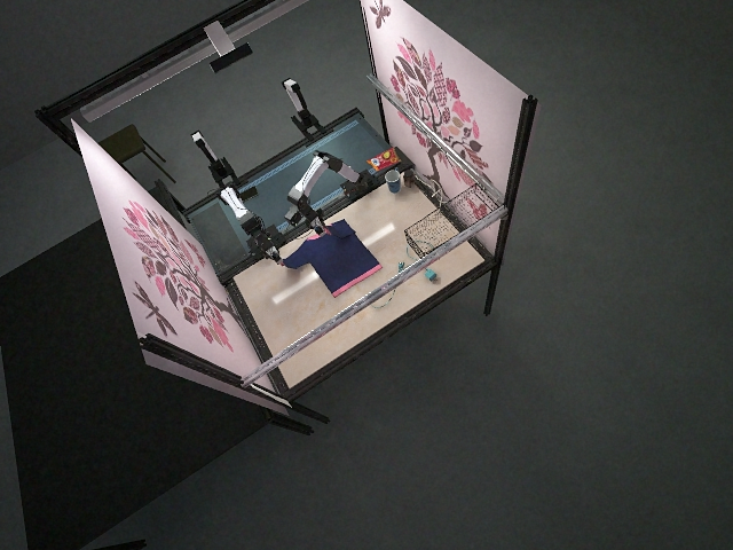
The depth of the point at [408, 146] is 225 cm.
The point at [527, 217] sits 290 cm from the camera.
The point at [535, 197] lies at roughly 295 cm from the camera.
The straight-line distance between the point at [103, 305] and the point at [337, 405] is 148 cm.
The nearer to the camera, of the point at [206, 430] and the point at [103, 305], is the point at [206, 430].
